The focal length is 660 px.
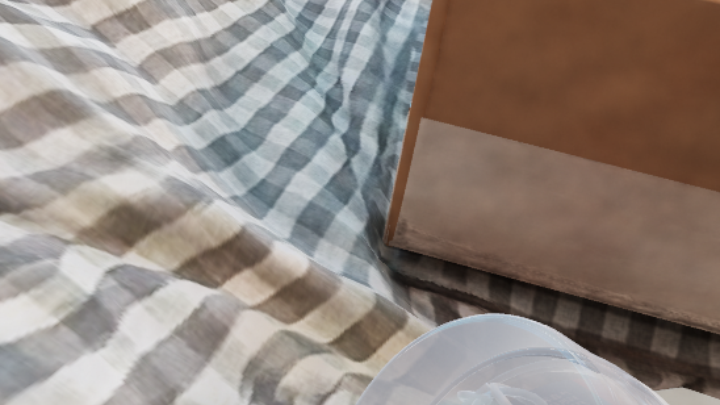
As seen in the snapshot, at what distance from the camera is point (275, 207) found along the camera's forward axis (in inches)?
8.41

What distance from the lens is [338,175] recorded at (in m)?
0.239

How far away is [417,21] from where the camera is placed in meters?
0.370

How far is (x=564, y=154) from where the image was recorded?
19.1 cm

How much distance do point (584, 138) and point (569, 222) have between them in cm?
3.1

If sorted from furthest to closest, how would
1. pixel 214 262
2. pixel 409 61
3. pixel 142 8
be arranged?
1. pixel 409 61
2. pixel 142 8
3. pixel 214 262

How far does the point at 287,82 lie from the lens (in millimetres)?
276

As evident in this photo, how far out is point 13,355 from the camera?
4.03 inches

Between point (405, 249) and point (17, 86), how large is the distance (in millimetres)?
130

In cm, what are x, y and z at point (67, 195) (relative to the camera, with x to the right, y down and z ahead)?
(-6.4, -0.2, 14.4)

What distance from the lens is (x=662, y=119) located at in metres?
0.177

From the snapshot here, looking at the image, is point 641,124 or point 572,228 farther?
point 572,228

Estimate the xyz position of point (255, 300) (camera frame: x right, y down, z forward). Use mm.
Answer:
(-26, 24, 163)

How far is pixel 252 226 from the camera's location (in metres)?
0.177

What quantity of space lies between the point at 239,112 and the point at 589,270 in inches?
5.37

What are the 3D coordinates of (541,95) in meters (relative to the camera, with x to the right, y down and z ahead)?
(0.049, -0.029, 0.181)

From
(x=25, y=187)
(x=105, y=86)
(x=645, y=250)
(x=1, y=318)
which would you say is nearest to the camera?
(x=1, y=318)

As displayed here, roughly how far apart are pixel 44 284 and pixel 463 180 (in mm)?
127

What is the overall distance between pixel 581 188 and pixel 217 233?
0.352ft

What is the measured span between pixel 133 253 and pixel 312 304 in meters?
0.048

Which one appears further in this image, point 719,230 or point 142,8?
point 142,8

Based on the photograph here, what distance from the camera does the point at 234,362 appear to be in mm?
146

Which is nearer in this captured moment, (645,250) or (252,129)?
(645,250)
